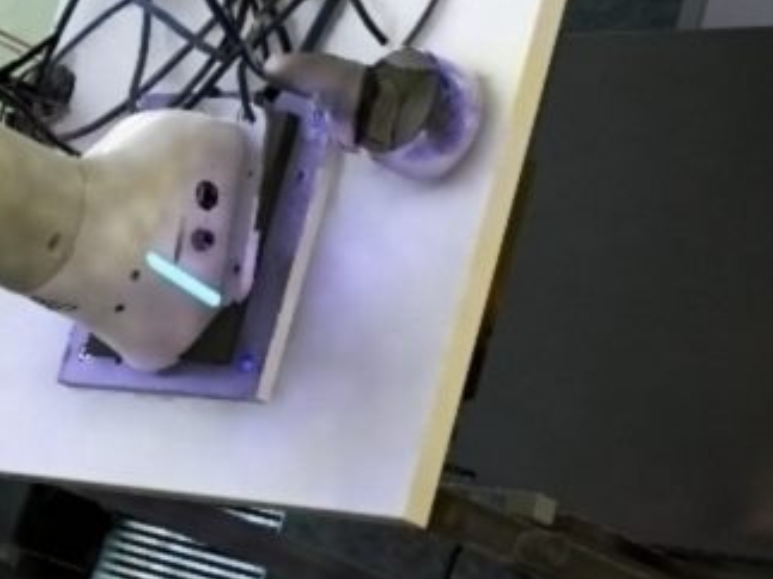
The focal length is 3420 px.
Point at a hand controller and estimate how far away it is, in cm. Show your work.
Location: (367, 104)
Opposite edges: (284, 52), (473, 139)
Apparent size = √((473 − 284)² + (139 − 52)²) = 208 px
True size ≈ 15.3 cm
Distance from the camera = focal length × true size / apparent size = 3420 × 15.3 / 208 = 251.6 cm
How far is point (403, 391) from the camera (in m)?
2.46
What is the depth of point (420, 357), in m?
2.46
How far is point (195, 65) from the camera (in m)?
2.79
